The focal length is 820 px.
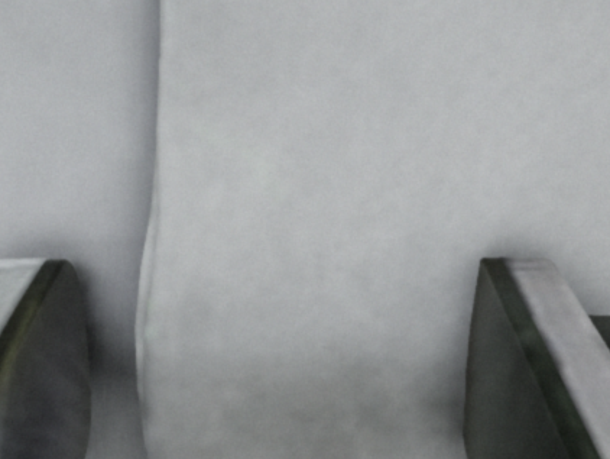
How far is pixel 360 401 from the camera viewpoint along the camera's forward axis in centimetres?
7.9

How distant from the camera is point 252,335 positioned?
71mm

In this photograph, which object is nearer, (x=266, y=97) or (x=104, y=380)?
(x=266, y=97)

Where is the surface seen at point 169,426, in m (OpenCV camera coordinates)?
(-0.012, 0.017, 0.072)

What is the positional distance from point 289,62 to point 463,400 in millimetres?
39

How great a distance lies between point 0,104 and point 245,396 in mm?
34

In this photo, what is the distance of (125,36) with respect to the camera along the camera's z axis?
0.071 meters

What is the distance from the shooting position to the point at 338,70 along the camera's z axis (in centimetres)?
6.4

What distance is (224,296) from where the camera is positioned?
0.068 meters

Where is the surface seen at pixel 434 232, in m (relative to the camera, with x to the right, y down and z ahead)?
(0.011, 0.000, 0.072)

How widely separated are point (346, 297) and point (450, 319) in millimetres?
12

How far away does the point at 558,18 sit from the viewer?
0.065m

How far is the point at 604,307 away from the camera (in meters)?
0.080

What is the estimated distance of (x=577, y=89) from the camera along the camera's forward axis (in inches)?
2.65

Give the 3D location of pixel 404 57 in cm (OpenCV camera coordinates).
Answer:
(0.8, -1.4, 6.5)

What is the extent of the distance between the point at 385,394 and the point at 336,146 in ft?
0.088

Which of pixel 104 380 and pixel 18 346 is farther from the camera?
pixel 104 380

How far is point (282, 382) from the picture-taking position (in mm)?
75

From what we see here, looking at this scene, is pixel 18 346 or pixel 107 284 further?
pixel 107 284
